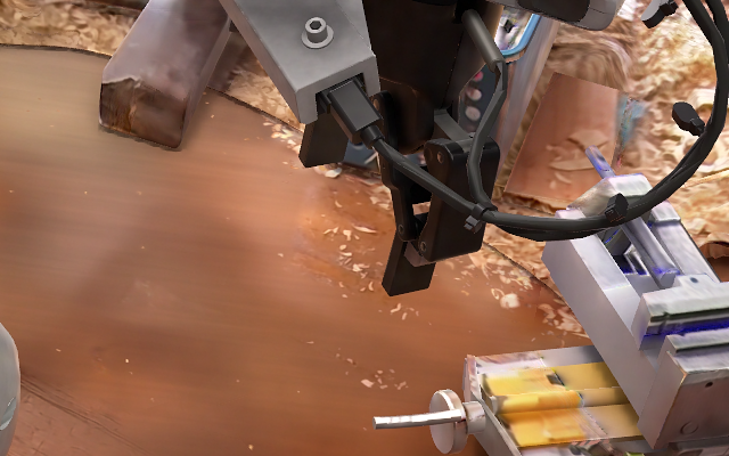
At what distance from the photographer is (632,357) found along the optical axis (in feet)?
3.64

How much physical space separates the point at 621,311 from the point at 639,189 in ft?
0.27

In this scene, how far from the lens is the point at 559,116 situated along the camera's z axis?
4.536 feet

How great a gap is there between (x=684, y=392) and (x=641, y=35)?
50.0cm

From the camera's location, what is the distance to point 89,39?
1.38 metres

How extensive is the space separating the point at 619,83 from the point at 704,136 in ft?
2.27

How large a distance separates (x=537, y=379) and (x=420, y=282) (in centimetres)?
18.9

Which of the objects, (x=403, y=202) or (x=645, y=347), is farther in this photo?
(x=645, y=347)

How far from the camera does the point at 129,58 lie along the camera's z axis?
1308mm

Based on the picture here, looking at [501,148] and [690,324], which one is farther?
[501,148]

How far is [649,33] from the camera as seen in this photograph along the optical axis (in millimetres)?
1520

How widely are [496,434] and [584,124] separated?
33.0 cm

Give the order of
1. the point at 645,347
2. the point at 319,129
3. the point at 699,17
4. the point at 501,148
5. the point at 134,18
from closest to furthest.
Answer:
1. the point at 699,17
2. the point at 319,129
3. the point at 645,347
4. the point at 501,148
5. the point at 134,18

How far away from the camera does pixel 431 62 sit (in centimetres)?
89.8

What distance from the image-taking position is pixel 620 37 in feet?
4.91

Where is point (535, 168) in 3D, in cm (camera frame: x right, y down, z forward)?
(11.1, -3.9, 134.5)

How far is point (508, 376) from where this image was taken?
1143 mm

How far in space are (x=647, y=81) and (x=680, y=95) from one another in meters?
0.03

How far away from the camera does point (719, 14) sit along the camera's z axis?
2.436 ft

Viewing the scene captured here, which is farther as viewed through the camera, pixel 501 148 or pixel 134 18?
pixel 134 18

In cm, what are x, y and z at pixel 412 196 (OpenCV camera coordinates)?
(2.2, -1.4, 95.2)

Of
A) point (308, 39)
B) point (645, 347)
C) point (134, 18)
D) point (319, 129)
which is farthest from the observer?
point (134, 18)

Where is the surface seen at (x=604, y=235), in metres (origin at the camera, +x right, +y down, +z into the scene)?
(0.136, 0.004, 1.179)
